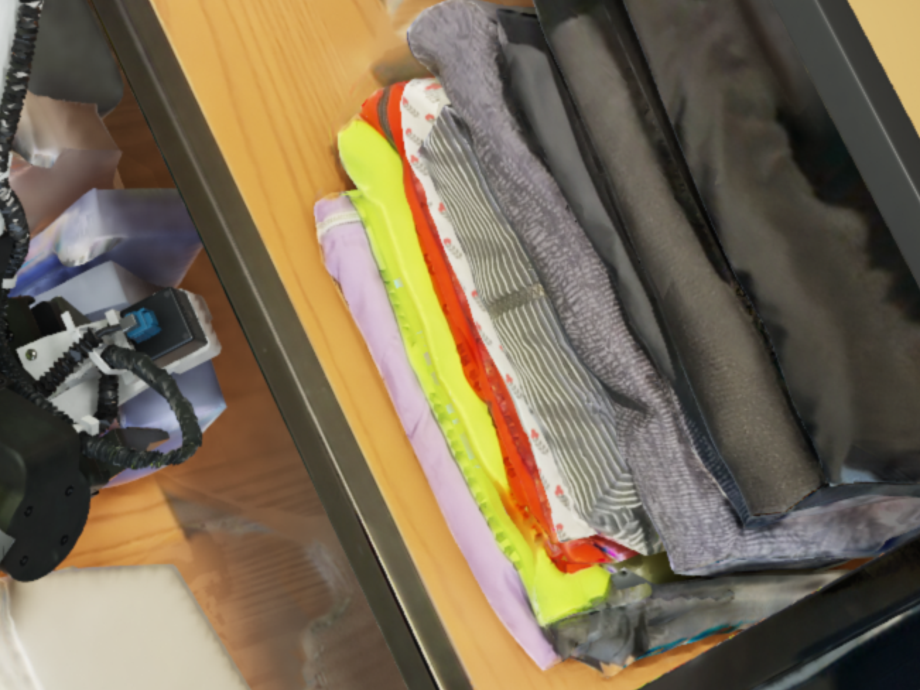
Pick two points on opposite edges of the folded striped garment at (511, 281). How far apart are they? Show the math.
Physical size: about 21.5 cm
Endpoints: (435, 120), (639, 552)
Apparent size = sqrt((639 - 435)^2 + (552 - 120)^2) = 478 px
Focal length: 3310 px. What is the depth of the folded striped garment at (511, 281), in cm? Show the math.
Distance = focal length * physical size / apparent size = 3310 * 21.5 / 478 = 148.9 cm
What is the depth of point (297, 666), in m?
1.817
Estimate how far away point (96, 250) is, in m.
1.694
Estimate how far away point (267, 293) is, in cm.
151.3
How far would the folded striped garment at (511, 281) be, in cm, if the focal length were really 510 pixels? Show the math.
Distance = focal length * physical size / apparent size = 510 * 21.5 / 478 = 22.9 cm
